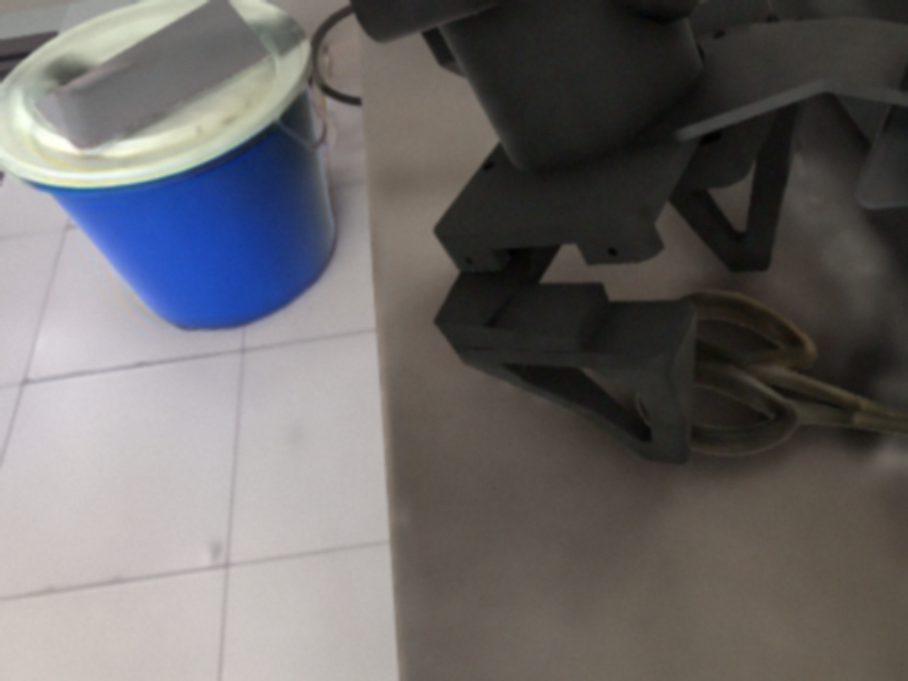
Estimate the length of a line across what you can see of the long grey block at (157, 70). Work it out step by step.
True size ~ 34.5 cm
Opposite edges: (51, 125), (247, 25)
Apparent size = sqrt((247 - 51)**2 + (125 - 25)**2) = 220 px
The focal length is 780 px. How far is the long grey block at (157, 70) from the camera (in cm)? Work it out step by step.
Depth = focal length * true size / apparent size = 780 * 34.5 / 220 = 122.3 cm
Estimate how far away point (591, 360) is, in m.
0.190
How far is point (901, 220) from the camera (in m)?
0.310
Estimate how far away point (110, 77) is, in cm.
122.3
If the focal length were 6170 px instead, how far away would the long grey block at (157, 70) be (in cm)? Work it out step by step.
Depth = focal length * true size / apparent size = 6170 * 34.5 / 220 = 967.6 cm
